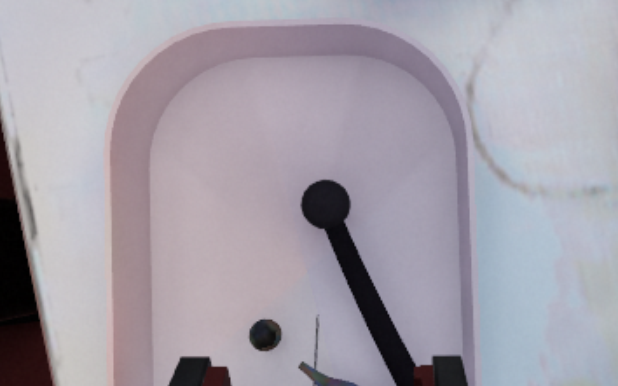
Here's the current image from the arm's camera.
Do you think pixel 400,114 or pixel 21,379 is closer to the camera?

Pixel 400,114

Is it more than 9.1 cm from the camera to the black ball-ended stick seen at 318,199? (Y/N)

Y

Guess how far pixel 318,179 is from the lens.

19.0 cm

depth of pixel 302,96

19.2 cm

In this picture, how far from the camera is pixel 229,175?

19.3 cm

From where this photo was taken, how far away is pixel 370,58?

18.7 cm

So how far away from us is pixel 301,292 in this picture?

18.8 cm

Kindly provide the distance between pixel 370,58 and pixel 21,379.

99.6 cm

